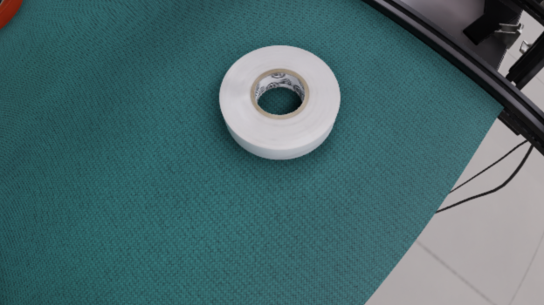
The white tape at pixel (249, 76) has a width of 0.07 metres.
The white tape at pixel (249, 76) is at a depth of 0.20 metres.
